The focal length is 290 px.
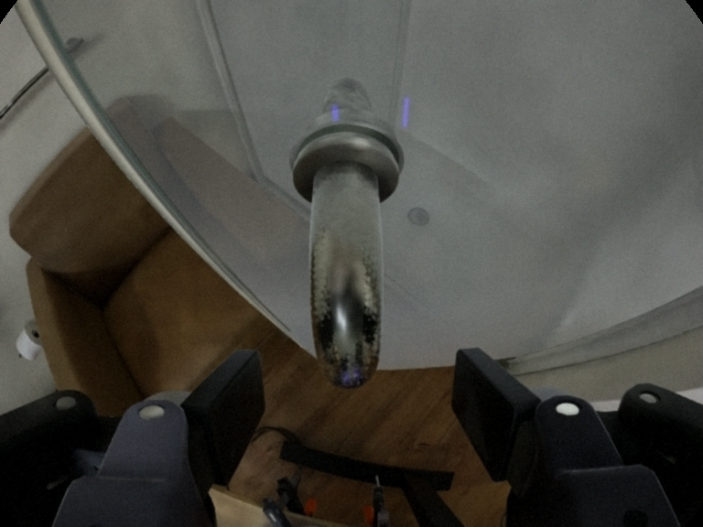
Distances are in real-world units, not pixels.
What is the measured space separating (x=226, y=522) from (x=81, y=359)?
0.561m

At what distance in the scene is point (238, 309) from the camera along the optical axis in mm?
769

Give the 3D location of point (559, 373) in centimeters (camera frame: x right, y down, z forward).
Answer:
(63.9, 33.8, 69.7)

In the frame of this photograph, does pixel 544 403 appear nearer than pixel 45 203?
Yes

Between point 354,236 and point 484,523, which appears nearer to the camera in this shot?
point 354,236

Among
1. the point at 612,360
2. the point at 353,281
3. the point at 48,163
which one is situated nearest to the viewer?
the point at 353,281

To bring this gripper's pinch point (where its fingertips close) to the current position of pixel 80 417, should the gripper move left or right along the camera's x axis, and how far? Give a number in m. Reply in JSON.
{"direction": "left", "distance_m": 0.049}

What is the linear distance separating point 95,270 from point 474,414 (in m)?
1.092

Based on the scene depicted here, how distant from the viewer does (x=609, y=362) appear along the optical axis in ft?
1.637

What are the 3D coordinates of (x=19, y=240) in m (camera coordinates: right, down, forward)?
(-0.982, -0.069, 0.459)

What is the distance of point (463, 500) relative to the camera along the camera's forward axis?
90.2cm

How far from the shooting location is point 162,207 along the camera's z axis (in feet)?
0.338

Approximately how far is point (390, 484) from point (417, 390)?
0.408 metres

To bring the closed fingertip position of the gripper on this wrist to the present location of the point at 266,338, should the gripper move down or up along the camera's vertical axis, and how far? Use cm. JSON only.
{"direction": "down", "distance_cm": 21.2}

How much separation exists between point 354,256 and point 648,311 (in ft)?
2.566

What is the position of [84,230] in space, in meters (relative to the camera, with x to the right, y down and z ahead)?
(-0.811, -0.102, 0.626)

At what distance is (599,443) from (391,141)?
8.5cm

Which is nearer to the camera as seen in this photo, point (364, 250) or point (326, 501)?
point (364, 250)

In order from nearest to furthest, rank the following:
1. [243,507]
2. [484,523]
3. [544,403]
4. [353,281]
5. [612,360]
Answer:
[544,403], [353,281], [243,507], [612,360], [484,523]

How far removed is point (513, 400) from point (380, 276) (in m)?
0.041

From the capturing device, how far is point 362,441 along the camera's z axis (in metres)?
1.031

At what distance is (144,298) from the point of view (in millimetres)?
768

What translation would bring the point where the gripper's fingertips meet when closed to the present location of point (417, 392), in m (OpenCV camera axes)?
(0.272, 0.496, 1.026)

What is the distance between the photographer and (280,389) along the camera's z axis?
111.6 cm

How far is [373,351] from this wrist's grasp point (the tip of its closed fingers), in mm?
20

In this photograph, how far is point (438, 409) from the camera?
108.0cm

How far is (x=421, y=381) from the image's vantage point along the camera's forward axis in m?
1.132
